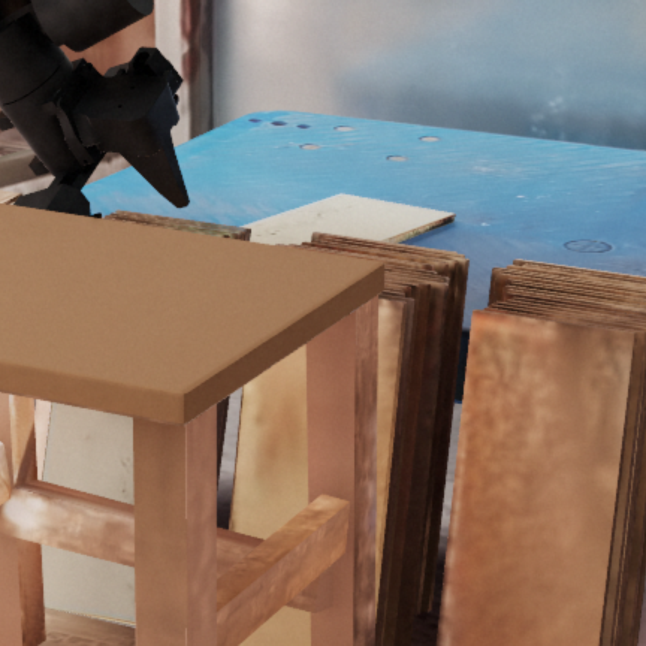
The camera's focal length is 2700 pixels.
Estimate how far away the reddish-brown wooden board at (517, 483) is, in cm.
178.9
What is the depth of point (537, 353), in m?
1.73
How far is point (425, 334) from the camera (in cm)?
180.7
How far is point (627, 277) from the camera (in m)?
1.82
